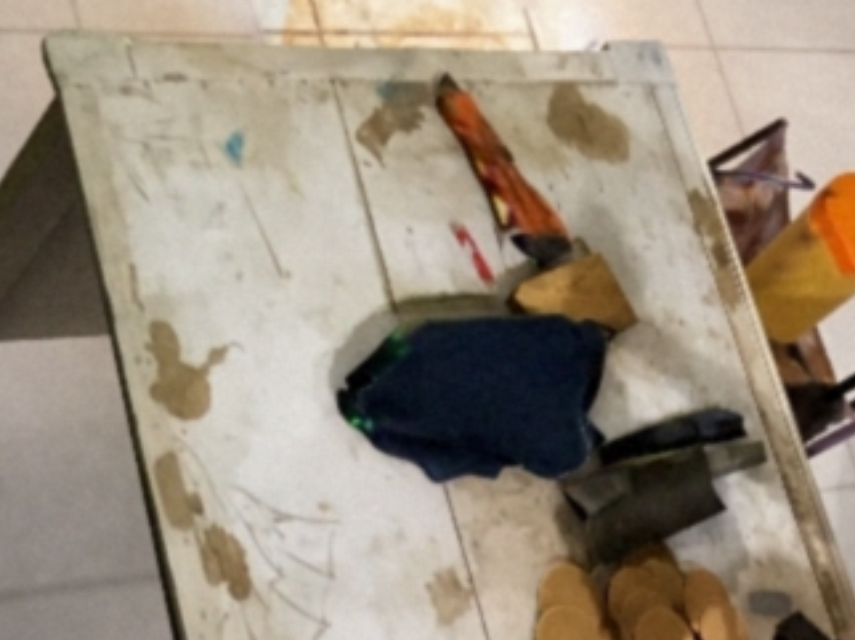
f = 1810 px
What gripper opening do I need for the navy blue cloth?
12 cm
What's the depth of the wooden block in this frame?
149 cm
